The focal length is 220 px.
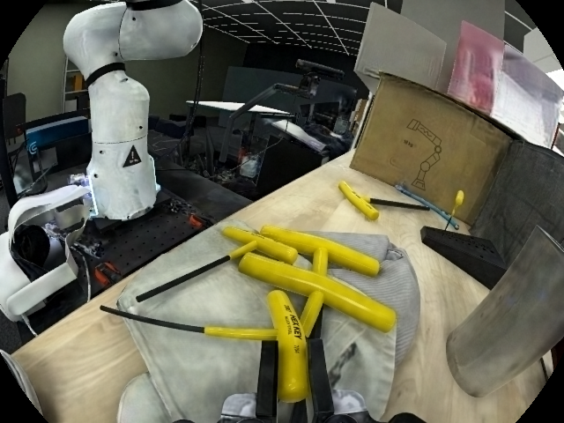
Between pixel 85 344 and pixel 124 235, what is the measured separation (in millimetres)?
281

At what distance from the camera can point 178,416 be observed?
0.067 meters

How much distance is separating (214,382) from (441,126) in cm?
71.3

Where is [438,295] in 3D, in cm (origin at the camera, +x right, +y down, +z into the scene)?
(21.2, 11.4, 22.6)

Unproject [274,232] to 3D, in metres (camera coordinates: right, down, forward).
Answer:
(-0.007, 0.020, 0.208)

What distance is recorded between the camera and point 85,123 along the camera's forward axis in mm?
454

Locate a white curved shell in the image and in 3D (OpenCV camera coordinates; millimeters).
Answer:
(47, 203), at (-347, -12, 185)

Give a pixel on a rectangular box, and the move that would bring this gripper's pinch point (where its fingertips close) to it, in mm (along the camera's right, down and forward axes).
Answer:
[475, 73], offset (559, -465, 273)

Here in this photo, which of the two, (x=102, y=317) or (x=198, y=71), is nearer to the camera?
(x=102, y=317)

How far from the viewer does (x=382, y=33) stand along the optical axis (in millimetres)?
512

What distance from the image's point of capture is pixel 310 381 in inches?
2.37

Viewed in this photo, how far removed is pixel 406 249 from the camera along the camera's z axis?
0.311 m

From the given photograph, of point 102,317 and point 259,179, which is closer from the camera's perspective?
point 102,317

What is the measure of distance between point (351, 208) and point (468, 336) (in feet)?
0.982

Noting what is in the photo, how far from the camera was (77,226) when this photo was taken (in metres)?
0.295

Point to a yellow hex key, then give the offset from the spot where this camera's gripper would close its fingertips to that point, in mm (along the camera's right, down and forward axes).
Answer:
(316, 294), offset (21, -4, 63)

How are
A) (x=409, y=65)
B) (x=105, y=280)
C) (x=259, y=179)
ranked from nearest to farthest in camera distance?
(x=105, y=280), (x=409, y=65), (x=259, y=179)

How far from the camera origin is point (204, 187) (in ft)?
1.928

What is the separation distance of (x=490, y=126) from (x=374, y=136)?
386 millimetres

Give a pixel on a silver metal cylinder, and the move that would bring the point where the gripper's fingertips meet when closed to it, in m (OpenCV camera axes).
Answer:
(494, 327), offset (0.178, 0.035, 0.017)

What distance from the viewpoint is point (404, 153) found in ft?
1.849
